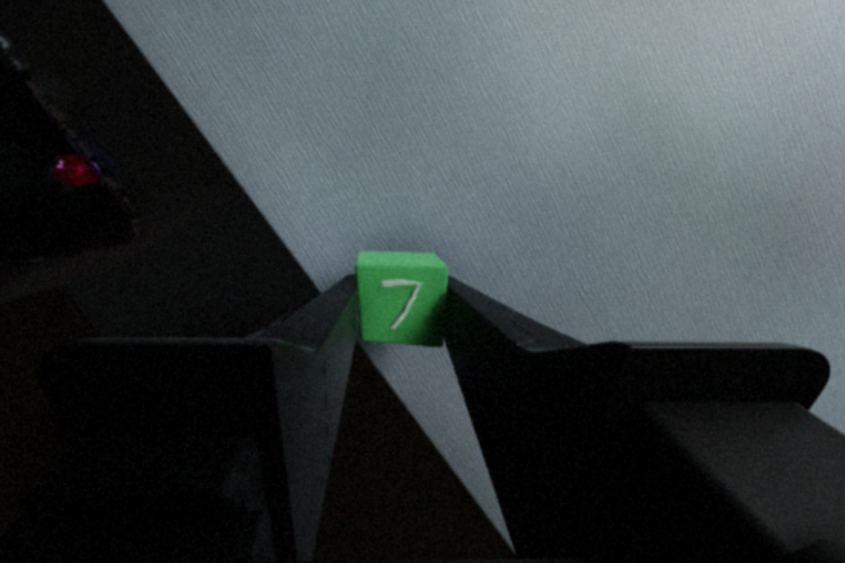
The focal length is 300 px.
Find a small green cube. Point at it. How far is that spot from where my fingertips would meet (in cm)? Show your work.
Where the fingertips would meet: at (395, 290), depth ≈ 11.2 cm
Small green cube: at (399, 293), depth ≈ 9.6 cm
Forward = object depth - fingertip depth = 9.6 - 11.2 = -1.6 cm
Right of the fingertips ≈ 0.1 cm
Down from the fingertips ≈ -0.1 cm
Straight-line distance = sqrt(forward^2 + right^2 + down^2) = sqrt((-1.6)^2 + 0.1^2 + (-0.1)^2) = 1.6 cm
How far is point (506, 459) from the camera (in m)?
0.065
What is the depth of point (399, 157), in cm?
12.7
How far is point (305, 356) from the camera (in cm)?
4.9
